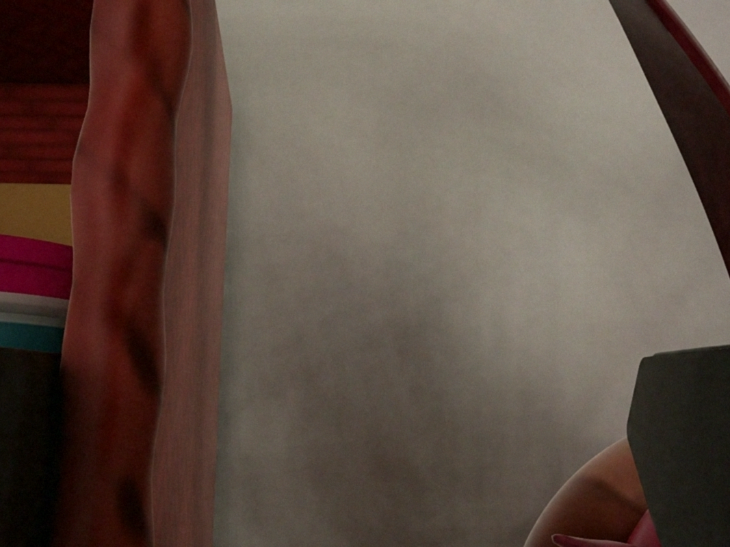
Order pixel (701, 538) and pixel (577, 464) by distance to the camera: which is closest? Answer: pixel (701, 538)
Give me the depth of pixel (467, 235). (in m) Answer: 0.285 meters
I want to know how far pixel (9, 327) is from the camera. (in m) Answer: 0.186 meters
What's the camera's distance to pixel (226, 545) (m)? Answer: 0.265 meters
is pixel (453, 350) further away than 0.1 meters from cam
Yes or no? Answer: yes
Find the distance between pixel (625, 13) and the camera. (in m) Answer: 0.143 meters
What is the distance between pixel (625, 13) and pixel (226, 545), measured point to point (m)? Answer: 0.180 meters
